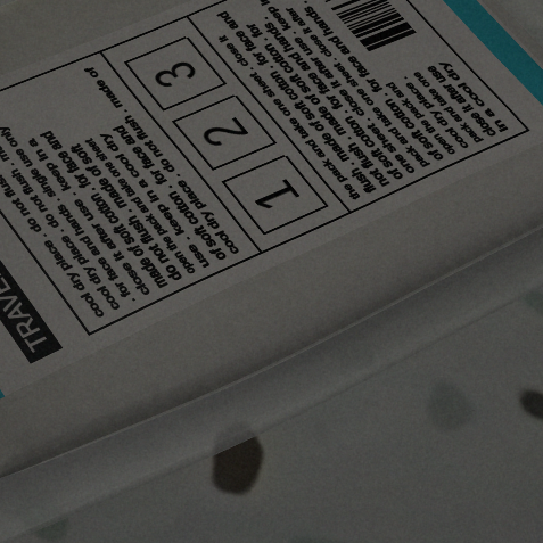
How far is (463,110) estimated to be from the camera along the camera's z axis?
0.41 metres

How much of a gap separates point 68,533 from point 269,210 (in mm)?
65

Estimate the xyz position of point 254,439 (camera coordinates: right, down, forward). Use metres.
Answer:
(-0.003, 0.027, 0.382)

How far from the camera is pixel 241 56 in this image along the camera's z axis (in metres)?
0.42

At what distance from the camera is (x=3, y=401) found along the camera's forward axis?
37.0 cm

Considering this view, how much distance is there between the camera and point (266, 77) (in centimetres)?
41.4

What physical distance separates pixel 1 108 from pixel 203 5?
0.143 feet

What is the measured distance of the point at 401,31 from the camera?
424 mm

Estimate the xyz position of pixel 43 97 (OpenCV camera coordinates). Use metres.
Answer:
(-0.039, -0.030, 0.408)

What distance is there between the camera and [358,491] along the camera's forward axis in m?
0.38

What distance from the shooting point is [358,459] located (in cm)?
38.1

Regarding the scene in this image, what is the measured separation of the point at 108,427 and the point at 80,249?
3.3 centimetres

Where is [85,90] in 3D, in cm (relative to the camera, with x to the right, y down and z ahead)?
(-3.2, -3.1, 41.0)

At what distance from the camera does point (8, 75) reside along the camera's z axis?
410 mm

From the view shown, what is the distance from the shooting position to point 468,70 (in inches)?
16.52
